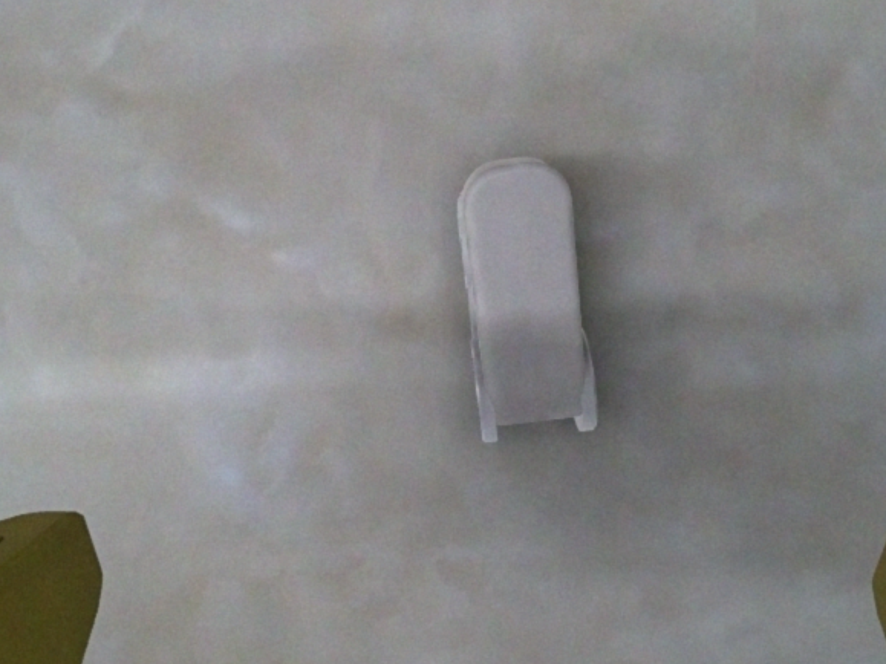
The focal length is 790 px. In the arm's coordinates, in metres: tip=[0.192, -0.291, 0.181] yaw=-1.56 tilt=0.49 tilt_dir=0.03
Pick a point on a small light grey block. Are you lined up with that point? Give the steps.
Small light grey block: pixel (524, 262)
Going straight down, the gripper lands at: (478, 408)
Offset right in the picture ≈ 0.009 m
Offset up in the picture ≈ 0.034 m
Picture right, in the arm's axes = (cos(yaw), sin(yaw)) = (cos(-1.56), sin(-1.56)) = (0.011, -1.000)
Picture up, in the arm's axes = (-sin(yaw), cos(yaw)) = (1.000, 0.011)
Move = offset right · picture right + offset up · picture up = 0.009 · (0.011, -1.000) + 0.034 · (1.000, 0.011) = (0.034, -0.009) m
New position = tip + move = (0.192, -0.291) + (0.034, -0.009) = (0.226, -0.300) m
Length of the move = √(0.034² + (-0.009)²) = 0.035 m
Lined up (within 0.02 m)? 0.035 ≥ 0.02, so no
